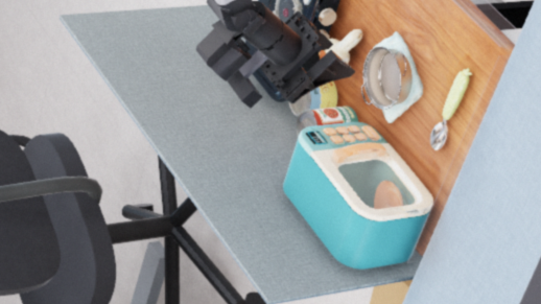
> Need depth of the spot at (403, 126) from the camera.
Roughly 2.84 m
> What's the depth to the spot at (439, 60)?
Roughly 2.75 m
> What's the spatial distance between the spot at (439, 60) and the blue cloth at (389, 114)?
Roughly 0.15 m
